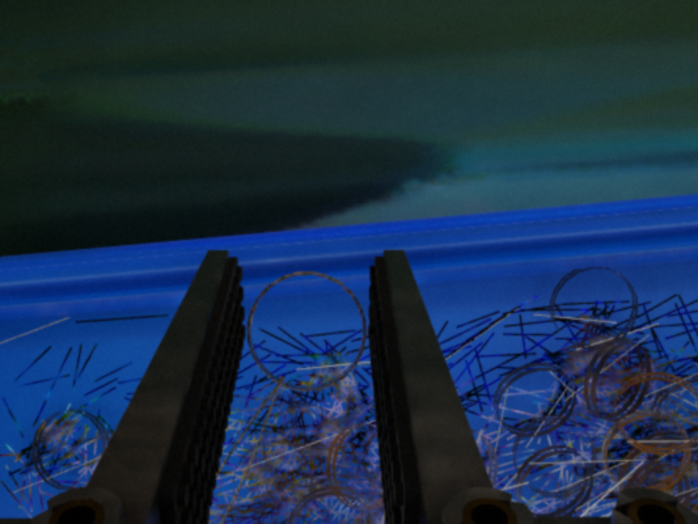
Kindly provide the distance between the surface at <94, 241> and the surface at <665, 1>. Use m.
Answer: 0.199 m
Which is at a greater distance from the camera, the surface at <445, 501> or the surface at <665, 1>?
Answer: the surface at <665, 1>
dist the surface at <682, 375> to the surface at <60, 231> (m)?
Answer: 0.208 m
How far away from the viewer does the surface at <60, 231> sit (m)?
Answer: 0.250 m
Estimate depth: the surface at <682, 375>. Use m.
Answer: 0.239 m
